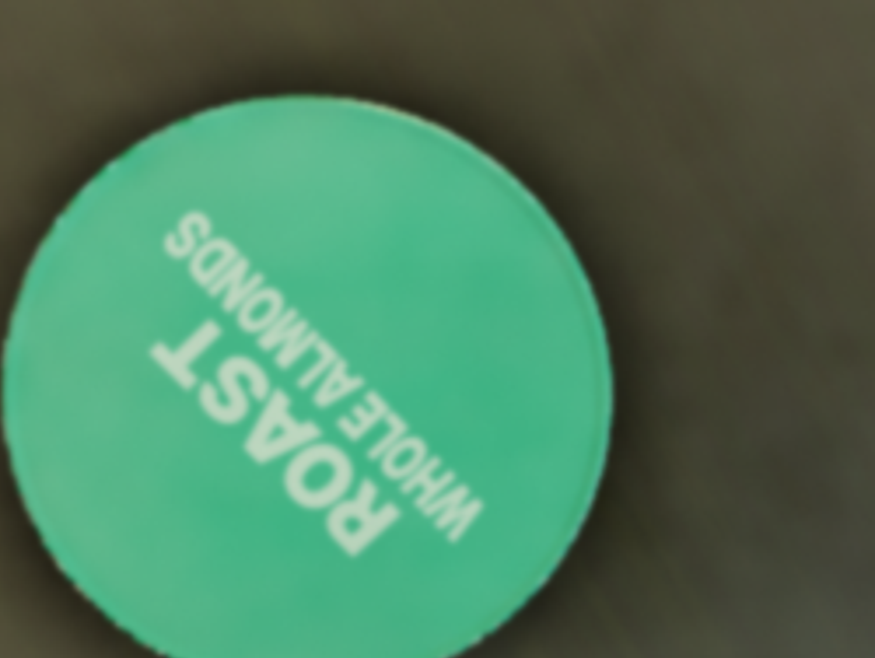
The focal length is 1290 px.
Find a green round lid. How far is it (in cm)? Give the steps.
Location: (250, 428)
Endpoints: (0, 393), (612, 393)
Span in the image = 612 - 0 = 612 px
True span ≈ 8.9 cm
Distance from the camera = focal length × true span / span in the image = 1290 × 8.9 / 612 = 18.8 cm
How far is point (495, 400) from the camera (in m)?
0.186
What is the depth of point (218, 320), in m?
0.184
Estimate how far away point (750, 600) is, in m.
0.199
